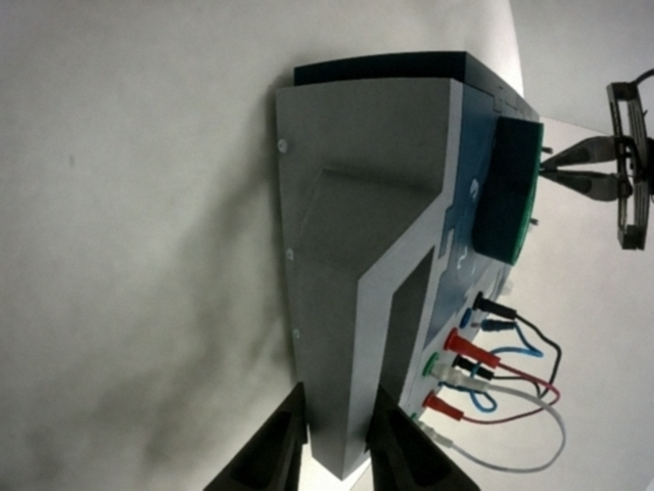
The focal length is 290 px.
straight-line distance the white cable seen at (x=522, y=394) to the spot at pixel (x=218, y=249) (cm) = 15.5
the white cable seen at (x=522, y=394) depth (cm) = 10.1
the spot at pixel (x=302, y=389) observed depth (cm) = 11.1
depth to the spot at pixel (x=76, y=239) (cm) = 7.8
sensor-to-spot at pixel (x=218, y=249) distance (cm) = 12.7
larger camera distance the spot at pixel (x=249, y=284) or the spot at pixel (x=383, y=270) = spot at pixel (x=249, y=284)
